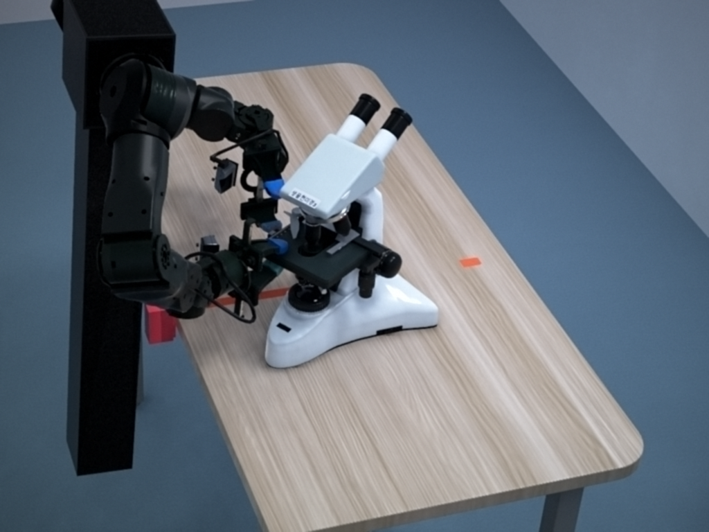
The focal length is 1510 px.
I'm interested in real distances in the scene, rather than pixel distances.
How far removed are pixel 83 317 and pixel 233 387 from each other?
249 millimetres

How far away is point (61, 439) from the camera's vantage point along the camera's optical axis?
3151mm

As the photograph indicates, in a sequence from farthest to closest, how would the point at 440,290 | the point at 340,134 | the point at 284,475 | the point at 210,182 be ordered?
the point at 210,182 → the point at 440,290 → the point at 340,134 → the point at 284,475

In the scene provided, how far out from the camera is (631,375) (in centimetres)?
343.9

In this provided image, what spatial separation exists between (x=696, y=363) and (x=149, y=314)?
1.621 metres

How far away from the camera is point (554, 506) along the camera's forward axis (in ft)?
7.501

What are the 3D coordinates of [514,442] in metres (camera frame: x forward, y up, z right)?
(2.158, -0.253, 0.228)

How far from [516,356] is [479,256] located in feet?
0.850

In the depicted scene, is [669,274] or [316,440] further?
[669,274]

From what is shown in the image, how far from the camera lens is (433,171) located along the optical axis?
107.16 inches

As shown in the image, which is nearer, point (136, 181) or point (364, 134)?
point (136, 181)

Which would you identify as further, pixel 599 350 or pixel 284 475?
pixel 599 350

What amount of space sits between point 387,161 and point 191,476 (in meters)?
0.813

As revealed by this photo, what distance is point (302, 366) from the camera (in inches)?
89.08

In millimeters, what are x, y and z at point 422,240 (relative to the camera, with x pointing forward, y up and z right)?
(2546, 43, 114)

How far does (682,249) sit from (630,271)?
0.187 m

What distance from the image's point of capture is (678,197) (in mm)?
4024

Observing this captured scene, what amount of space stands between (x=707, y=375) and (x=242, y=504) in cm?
113.9

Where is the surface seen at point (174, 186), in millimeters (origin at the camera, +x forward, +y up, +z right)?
(2629, 138, -313)

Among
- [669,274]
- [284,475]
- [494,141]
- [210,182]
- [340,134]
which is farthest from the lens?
[494,141]

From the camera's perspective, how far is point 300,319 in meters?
2.249

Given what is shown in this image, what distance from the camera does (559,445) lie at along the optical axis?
7.088ft

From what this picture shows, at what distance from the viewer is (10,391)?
10.694 ft
